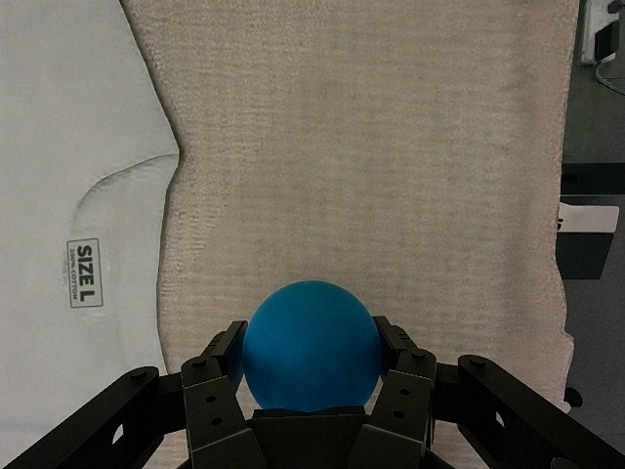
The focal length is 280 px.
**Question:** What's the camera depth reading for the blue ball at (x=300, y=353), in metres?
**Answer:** 0.104

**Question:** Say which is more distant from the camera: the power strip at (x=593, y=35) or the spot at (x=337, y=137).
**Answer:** power strip at (x=593, y=35)

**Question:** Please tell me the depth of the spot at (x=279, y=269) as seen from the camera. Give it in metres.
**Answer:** 0.203

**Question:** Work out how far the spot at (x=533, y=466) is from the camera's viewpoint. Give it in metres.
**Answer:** 0.069

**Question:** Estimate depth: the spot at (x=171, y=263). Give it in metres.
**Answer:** 0.203

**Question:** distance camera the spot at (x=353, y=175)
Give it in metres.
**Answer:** 0.197

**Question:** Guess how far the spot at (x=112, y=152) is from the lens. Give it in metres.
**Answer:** 0.192

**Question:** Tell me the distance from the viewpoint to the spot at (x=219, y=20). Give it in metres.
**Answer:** 0.187

